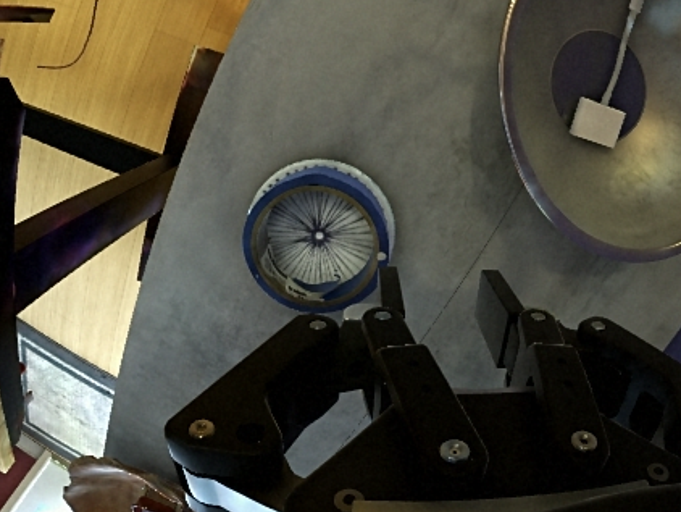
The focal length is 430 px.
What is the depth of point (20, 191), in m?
1.132
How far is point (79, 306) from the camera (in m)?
1.260
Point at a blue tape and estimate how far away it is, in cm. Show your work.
Pixel: (286, 286)
Edge pixels: (267, 190), (370, 293)
Span in the image = √((370 - 267)² + (293 - 190)²) = 146 px
True span ≈ 9.3 cm
Distance from the camera = focal length × true span / span in the image = 430 × 9.3 / 146 = 27.4 cm
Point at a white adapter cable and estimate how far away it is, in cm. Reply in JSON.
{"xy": [604, 120], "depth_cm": 24.6}
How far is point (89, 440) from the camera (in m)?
1.504
